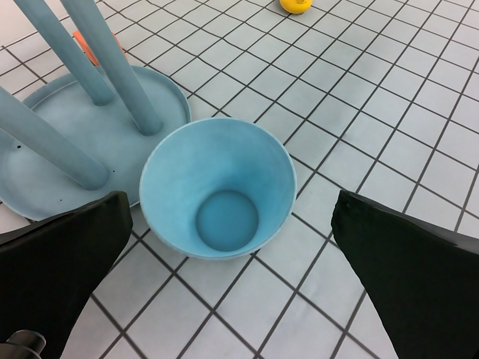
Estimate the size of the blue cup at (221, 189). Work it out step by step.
Physical size ≈ 7.6 cm
Edges: (139, 189), (297, 189)
Size in pixels = 297 - 139 = 158 px
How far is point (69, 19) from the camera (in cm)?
29.1
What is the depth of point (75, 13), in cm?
11.6
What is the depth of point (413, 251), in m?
0.061
